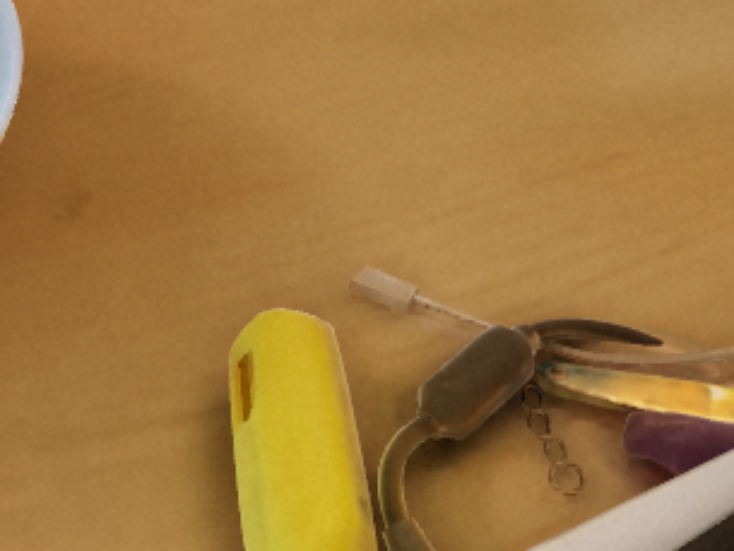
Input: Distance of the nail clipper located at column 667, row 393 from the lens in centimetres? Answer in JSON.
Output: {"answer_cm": 36.0}
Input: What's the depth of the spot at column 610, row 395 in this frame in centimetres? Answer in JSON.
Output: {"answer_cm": 35.8}
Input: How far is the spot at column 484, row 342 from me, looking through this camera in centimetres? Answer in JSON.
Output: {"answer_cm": 35.3}
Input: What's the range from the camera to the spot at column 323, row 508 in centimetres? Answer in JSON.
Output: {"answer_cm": 30.7}
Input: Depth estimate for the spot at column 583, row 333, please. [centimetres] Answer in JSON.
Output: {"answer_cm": 37.3}
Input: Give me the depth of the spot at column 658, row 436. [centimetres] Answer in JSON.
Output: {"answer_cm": 34.9}
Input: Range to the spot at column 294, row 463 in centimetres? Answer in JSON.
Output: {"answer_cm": 31.3}
